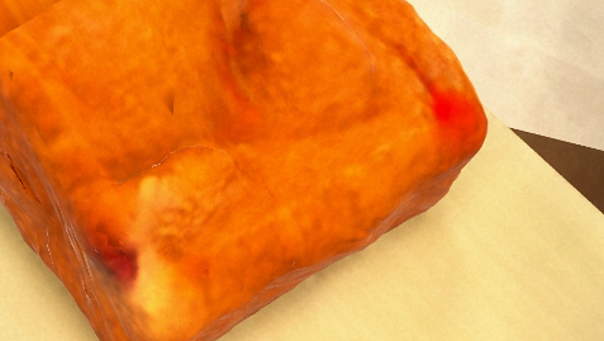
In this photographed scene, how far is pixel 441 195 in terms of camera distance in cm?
26.8

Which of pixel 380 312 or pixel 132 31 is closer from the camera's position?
pixel 132 31

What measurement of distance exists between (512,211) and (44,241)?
0.384 ft

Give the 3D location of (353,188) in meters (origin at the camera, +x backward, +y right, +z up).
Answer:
(-0.234, 0.011, -0.004)

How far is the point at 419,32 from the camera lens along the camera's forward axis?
9.98 inches

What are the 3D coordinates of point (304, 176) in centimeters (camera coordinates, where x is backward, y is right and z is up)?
(-23.2, 0.1, -0.1)

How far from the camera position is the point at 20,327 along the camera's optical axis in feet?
0.83

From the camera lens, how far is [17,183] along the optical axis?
9.38 inches

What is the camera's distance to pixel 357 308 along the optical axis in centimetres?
26.3

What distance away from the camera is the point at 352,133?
0.23 metres

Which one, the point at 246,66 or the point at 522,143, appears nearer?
the point at 246,66

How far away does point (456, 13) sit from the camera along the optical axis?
145.2cm

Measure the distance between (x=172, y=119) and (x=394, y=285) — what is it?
0.08 metres

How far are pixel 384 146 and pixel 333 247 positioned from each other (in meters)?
0.02

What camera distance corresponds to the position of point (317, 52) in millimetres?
234

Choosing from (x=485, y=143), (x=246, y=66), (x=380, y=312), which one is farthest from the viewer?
(x=485, y=143)

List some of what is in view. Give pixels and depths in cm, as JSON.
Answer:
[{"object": "orange-brown block", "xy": [191, 156], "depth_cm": 21.7}]

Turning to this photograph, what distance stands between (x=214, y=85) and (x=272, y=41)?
16mm
